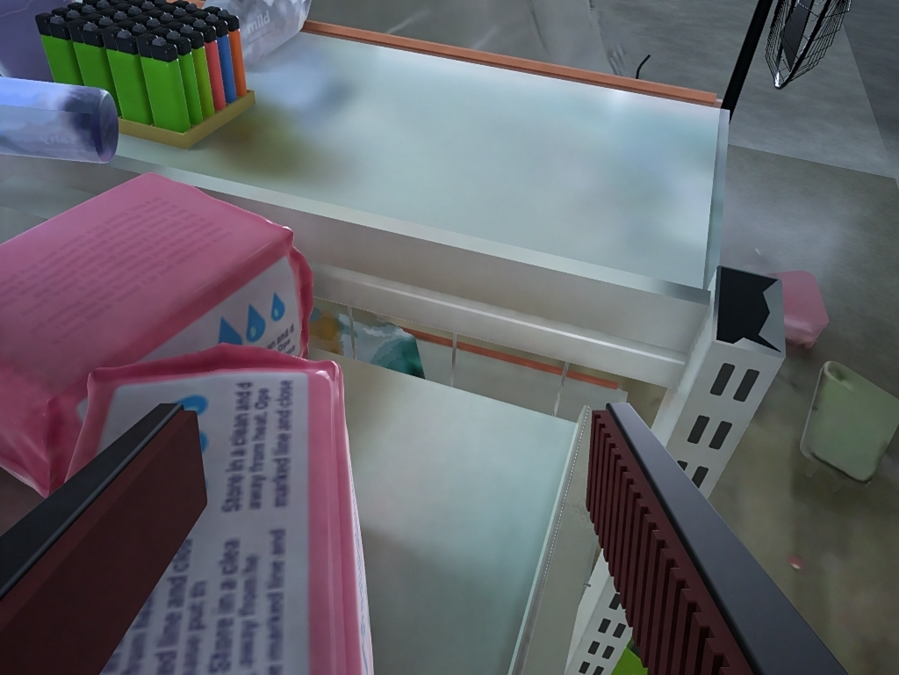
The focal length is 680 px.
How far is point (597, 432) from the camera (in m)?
0.128
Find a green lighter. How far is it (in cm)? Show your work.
Location: (162, 54)
Opposite edges: (146, 87), (181, 79)
Apparent size = sqrt((181 - 146)**2 + (87 - 79)**2) = 36 px
Real size ~ 2.2 cm
Distance = focal length * real size / apparent size = 680 * 2.2 / 36 = 41.6 cm
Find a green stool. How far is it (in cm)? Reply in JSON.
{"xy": [831, 441], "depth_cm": 175.0}
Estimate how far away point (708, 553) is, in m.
0.087
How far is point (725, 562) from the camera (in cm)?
8.5
